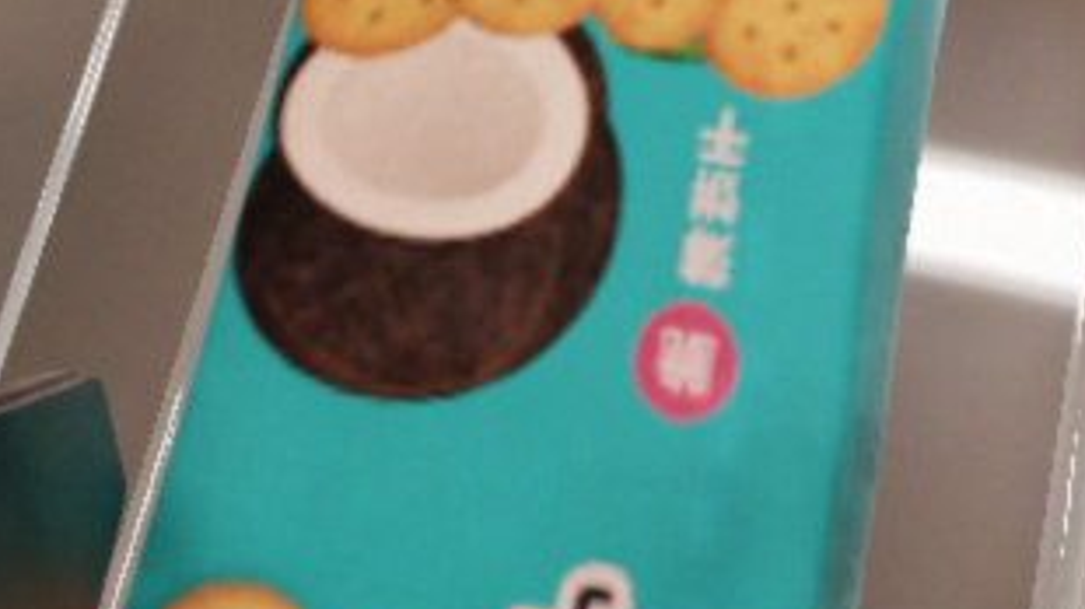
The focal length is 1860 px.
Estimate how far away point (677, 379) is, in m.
0.12
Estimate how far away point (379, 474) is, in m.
0.12
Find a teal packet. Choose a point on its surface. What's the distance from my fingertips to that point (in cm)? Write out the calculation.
Where the fingertips would meet: at (611, 424), depth ≈ 12.2 cm
Teal packet: at (593, 586), depth ≈ 11.8 cm
Forward = object depth - fingertip depth = 11.8 - 12.2 = -0.4 cm
Right of the fingertips ≈ -0.1 cm
Down from the fingertips ≈ 0.9 cm
Straight-line distance = √(forward² + right² + down²) = √((-0.4)² + (-0.1)² + 0.9²) = 1.0 cm
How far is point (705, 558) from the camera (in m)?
0.12
